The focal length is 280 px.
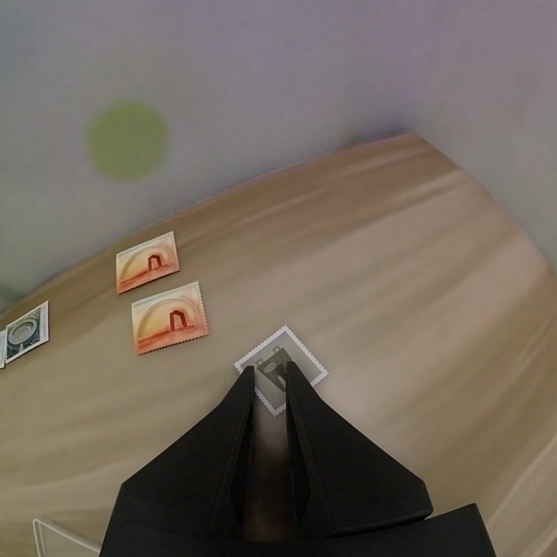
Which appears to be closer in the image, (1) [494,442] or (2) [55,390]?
(1) [494,442]

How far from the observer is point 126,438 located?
104 millimetres

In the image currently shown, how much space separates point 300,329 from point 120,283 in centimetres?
10.4

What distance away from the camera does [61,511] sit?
3.13 inches

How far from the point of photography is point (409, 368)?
0.113 m

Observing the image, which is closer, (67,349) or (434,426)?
(434,426)

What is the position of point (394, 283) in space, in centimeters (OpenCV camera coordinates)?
(5.9, 0.3, 13.5)

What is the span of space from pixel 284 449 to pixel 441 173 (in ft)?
0.670

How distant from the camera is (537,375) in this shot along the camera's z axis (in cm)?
10.0

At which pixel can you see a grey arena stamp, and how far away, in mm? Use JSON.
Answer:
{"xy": [25, 337], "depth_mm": 130}

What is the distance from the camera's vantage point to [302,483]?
77 millimetres

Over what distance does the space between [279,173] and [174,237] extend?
0.267ft

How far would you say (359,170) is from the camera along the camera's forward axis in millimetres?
179

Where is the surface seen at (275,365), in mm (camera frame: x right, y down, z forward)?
(-1, 37, 117)

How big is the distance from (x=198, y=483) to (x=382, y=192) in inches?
6.95

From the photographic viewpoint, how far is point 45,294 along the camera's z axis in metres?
0.148

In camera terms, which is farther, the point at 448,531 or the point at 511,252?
the point at 511,252

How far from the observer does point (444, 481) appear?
8.5 centimetres
